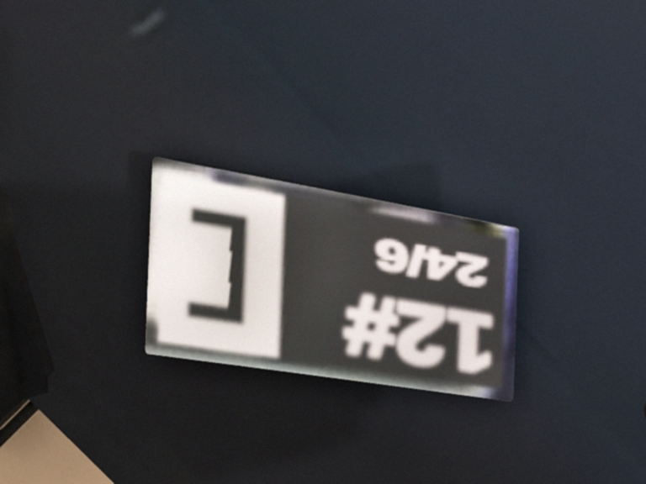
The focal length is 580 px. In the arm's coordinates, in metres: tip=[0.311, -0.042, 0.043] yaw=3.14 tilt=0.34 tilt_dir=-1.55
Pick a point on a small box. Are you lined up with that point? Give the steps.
Small box: pixel (328, 264)
Spot straight below the gripper: (345, 275)
Error right in the image ~ -0.003 m
Error up in the image ~ 0.002 m
Image right, in the arm's axes = (cos(yaw), sin(yaw)) = (cos(3.14), sin(3.14)) = (-1.000, 0.002)
Image up, in the arm's axes = (-sin(yaw), cos(yaw)) = (-0.002, -1.000)
Move = error right * image right + error up * image up = -0.003 * (-1.000, 0.002) + 0.002 * (-0.002, -1.000) = (0.003, -0.002) m
New position = tip + move = (0.311, -0.042) + (0.003, -0.002) = (0.314, -0.044) m
Distance to move = sqrt(0.003**2 + (-0.002)**2) = 0.004 m
Lined up (within 0.02 m)? 0.004 < 0.02, so yes
